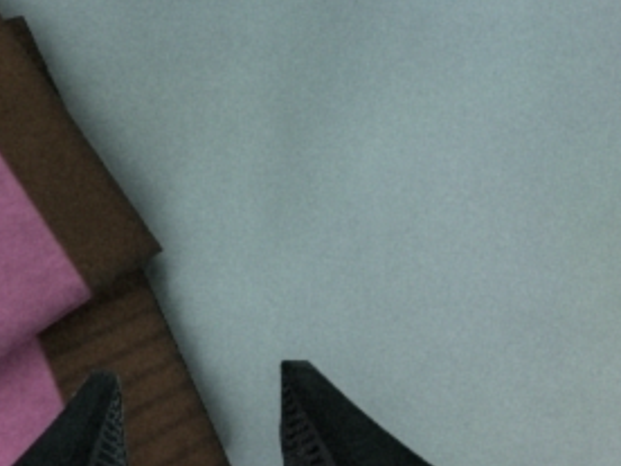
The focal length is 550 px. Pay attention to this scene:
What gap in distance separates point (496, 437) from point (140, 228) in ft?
0.395

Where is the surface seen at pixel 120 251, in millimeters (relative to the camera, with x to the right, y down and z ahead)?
(-50, 5, 138)

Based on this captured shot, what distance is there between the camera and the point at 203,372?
0.505ft

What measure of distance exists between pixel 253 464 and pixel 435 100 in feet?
0.447

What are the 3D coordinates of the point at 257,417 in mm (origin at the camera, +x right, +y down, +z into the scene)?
(-16, 50, 158)

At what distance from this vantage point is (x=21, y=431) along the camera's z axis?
0.121 meters

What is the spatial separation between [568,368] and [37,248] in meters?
0.166

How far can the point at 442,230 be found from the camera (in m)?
0.198

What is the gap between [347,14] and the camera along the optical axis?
206 millimetres

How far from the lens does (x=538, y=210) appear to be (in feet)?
0.707

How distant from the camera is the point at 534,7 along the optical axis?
243mm

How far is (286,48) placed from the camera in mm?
192

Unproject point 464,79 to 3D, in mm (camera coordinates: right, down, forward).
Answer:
(52, -57, 219)

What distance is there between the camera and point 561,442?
195mm

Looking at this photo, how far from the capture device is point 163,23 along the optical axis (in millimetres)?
175
